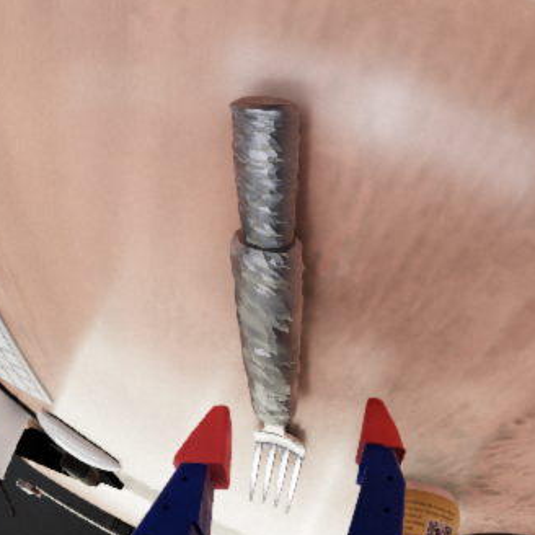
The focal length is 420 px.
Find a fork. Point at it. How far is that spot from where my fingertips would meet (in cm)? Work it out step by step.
Where the fingertips would meet: at (272, 424), depth ≈ 12.9 cm
Fork: at (258, 302), depth ≈ 10.7 cm
Ahead = object depth − fingertip depth = 10.7 − 12.9 = -2.2 cm
Right of the fingertips ≈ -0.3 cm
Down from the fingertips ≈ -3.8 cm
Total distance = √(ahead² + right² + down²) = √((-2.2)² + (-0.3)² + (-3.8)²) = 4.4 cm
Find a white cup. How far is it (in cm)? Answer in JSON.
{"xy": [0, 426], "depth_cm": 37.7}
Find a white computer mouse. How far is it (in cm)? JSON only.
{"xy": [70, 444], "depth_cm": 36.9}
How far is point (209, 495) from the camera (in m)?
0.110
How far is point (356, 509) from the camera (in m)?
0.096
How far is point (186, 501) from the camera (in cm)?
9.9
